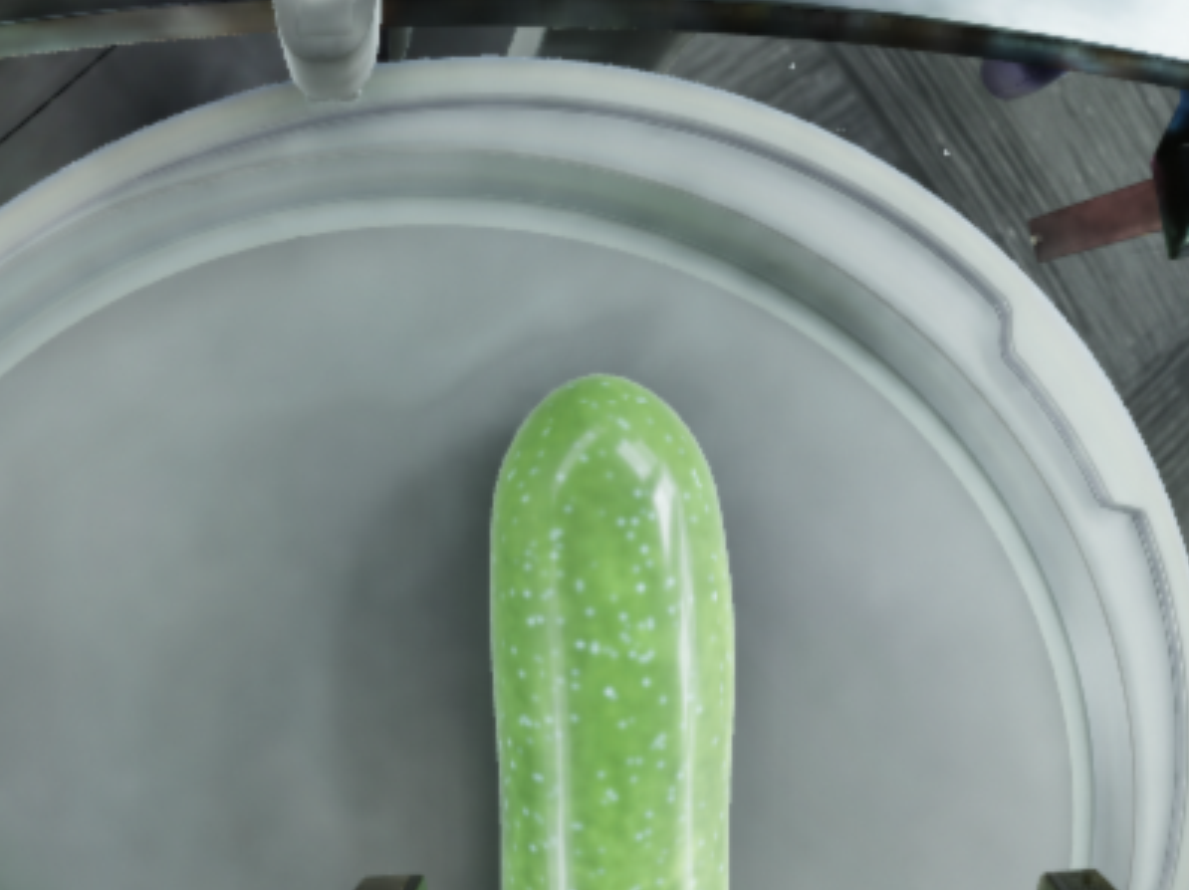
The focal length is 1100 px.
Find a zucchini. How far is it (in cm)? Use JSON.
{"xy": [625, 601], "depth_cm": 16.6}
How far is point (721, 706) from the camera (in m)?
0.176
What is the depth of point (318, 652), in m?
0.192
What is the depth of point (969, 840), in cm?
22.7
